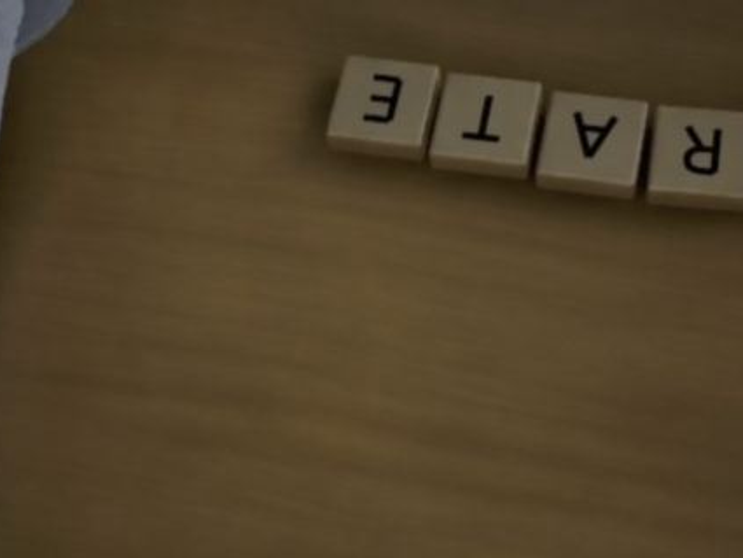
How wide do my fingers need to spread to hold the letter tile @ <590, 156>? (in cm) Answer: 1.9 centimeters
How far off is the letter tile @ <590, 156> from whoever took this picture? (in cm) Answer: 28.9 centimeters
